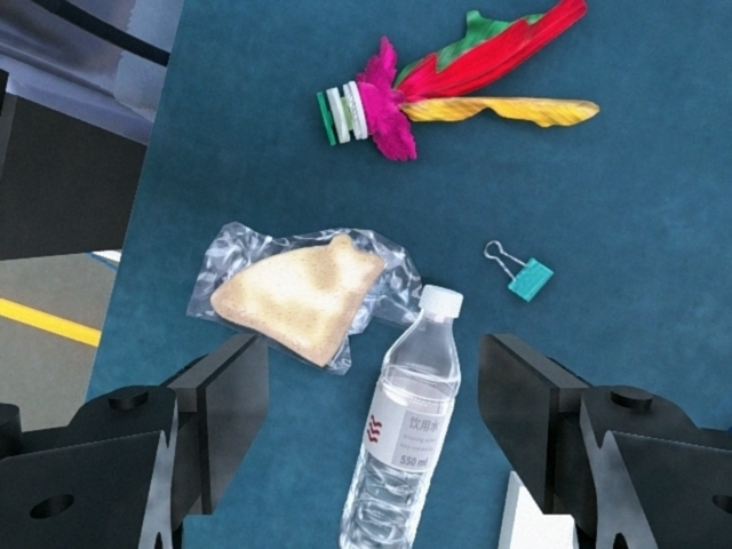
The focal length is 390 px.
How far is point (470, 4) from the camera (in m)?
0.309
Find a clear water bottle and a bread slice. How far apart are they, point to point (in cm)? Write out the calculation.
Clear water bottle: pixel (379, 479), depth ≈ 29.5 cm
Bread slice: pixel (316, 286), depth ≈ 31.3 cm
Offset across the image ≈ 15.3 cm
Depth offset = 31.3 − 29.5 = 1.8 cm
Total distance = √(offset across the image² + depth offset²) = √(15.3² + 1.8²) = 15.4 cm
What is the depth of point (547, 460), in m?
0.064
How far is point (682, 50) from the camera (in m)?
0.317
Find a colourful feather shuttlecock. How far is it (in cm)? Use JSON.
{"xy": [420, 80], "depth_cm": 29.5}
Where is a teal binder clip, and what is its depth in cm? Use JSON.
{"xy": [525, 284], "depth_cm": 33.0}
